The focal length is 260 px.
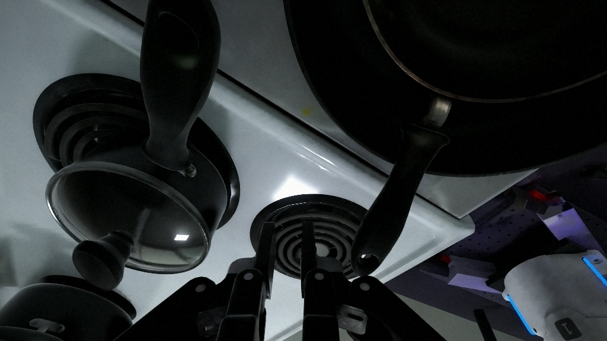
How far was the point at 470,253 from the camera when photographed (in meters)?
0.576

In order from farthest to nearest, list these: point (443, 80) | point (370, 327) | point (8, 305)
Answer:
point (8, 305), point (443, 80), point (370, 327)

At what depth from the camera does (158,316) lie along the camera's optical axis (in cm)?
9.5

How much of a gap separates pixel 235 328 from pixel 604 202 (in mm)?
692

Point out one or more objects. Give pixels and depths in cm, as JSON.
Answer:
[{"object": "small black saucepan", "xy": [181, 98], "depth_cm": 12.9}]

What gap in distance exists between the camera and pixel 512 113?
0.220 metres

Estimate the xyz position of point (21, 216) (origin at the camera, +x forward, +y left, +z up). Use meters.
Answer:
(0.395, 0.427, -0.069)

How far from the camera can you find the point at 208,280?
4.33 inches

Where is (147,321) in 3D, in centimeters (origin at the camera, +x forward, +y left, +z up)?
(9.3, 5.6, -5.4)

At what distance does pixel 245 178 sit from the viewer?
30.6 centimetres

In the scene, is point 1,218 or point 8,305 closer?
point 1,218

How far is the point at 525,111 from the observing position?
8.53 inches

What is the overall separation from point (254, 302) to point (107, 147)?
0.213 meters

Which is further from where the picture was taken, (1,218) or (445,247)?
(1,218)

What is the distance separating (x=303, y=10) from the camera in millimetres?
170

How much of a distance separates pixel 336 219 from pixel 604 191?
515mm

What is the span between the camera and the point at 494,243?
1.804 feet

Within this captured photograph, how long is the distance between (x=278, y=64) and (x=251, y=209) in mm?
188
